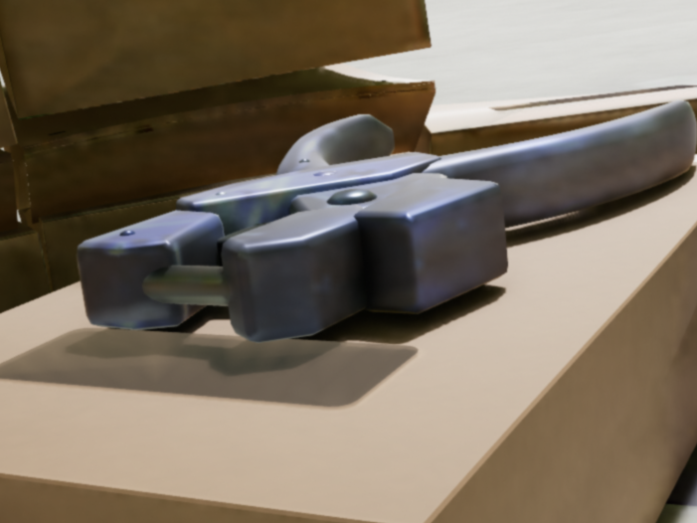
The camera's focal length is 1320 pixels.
Calculate the distance from the silver hand hole puncher at pixel [411, 252] to the spot at [346, 137]. Answer in cm. Number only. 14.4
What is the depth value of the spot at [631, 500]? Answer in cm. Number only. 26.1
Let me check the distance from the spot at [198, 123] to the spot at [335, 291]. Answer in cm. Number only. 19.6
Is the spot at [346, 137] farther from the camera than the spot at [157, 330], or is it the other way around? spot at [346, 137]
What's the distance between the spot at [631, 500] and the spot at [567, 378]? Answer in cm. Number only. 5.5
